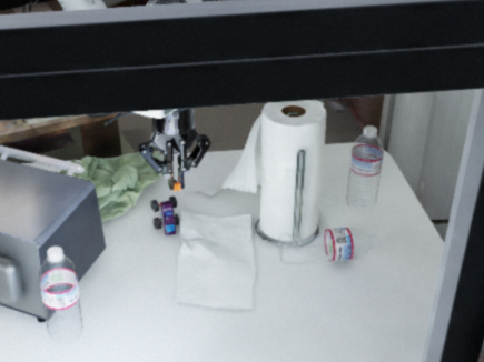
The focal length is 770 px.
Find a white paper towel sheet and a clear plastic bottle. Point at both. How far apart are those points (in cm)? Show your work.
White paper towel sheet: pixel (215, 253), depth: about 155.5 cm
Clear plastic bottle: pixel (341, 247), depth: about 149.9 cm
Difference across the image: about 24.1 cm
Depth difference = 155.5 - 149.9 = 5.6 cm
Total distance = sqrt(difference across the image^2 + depth difference^2) = sqrt(24.1^2 + 5.6^2) = 24.7 cm
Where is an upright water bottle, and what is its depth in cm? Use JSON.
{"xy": [366, 173], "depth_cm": 161.1}
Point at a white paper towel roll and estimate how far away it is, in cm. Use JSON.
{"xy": [272, 168], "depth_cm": 151.0}
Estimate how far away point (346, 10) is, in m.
0.669
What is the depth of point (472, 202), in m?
0.794
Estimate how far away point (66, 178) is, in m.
1.475
